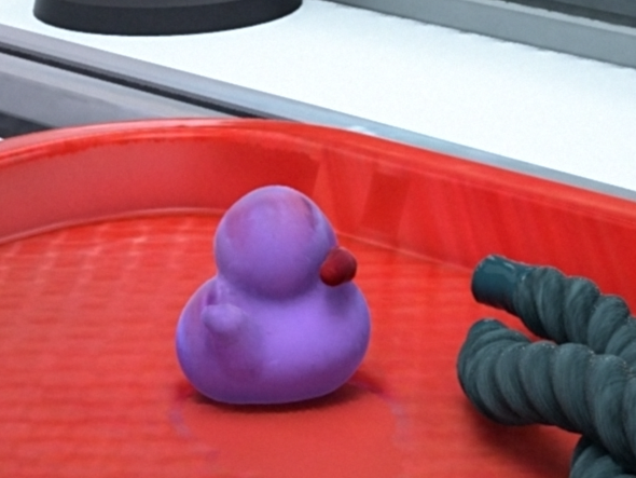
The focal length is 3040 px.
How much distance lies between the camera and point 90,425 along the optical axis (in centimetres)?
49.6

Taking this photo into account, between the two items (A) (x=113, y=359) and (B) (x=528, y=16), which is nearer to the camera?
(A) (x=113, y=359)

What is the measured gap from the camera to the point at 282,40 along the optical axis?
849 millimetres

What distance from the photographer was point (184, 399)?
506 mm

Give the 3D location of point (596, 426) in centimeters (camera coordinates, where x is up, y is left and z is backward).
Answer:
(-2.7, -4.0, -44.1)

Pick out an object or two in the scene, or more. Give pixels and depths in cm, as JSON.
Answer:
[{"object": "purple rubber duck", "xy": [235, 332], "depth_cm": 49.1}, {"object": "dark green rope", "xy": [612, 470], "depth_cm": 44.0}]

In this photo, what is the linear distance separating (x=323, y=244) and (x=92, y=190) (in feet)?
0.40

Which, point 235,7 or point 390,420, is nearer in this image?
point 390,420

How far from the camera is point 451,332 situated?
21.10 inches

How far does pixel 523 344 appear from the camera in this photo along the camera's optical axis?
1.545ft

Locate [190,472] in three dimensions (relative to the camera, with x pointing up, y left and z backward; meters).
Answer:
(-0.036, 0.020, -0.475)

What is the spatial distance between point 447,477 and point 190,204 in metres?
0.16

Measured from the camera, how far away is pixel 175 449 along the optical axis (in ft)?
1.59

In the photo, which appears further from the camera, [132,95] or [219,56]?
[219,56]

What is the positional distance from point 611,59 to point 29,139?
9.56 inches

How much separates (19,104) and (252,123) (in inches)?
3.76

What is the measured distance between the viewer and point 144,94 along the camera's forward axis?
2.209 feet

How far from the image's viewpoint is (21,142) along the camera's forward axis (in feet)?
2.00
